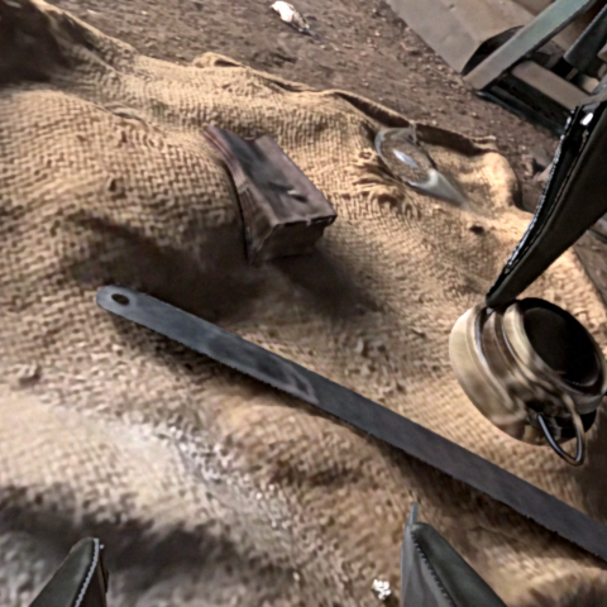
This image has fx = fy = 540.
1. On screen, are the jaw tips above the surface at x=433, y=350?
No.
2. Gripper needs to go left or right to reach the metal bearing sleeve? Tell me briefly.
Right, judging by the image.
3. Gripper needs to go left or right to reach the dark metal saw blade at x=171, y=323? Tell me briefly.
Left, judging by the image.
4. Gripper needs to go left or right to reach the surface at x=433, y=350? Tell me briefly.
Right, judging by the image.
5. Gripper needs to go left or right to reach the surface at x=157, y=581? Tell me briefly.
Left, judging by the image.
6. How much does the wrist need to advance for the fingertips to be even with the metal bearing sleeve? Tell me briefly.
About 3.0 inches.
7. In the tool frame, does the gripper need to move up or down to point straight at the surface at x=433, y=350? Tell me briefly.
The gripper should go down.
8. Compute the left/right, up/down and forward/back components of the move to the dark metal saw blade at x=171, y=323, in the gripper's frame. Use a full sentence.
Move the gripper 1.4 inches to the left, 2.0 inches down and 6.4 inches forward.
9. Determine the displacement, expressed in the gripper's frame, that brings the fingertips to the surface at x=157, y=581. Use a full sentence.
It's 1.3 inches to the left, 4.0 inches down and 2.5 inches forward.
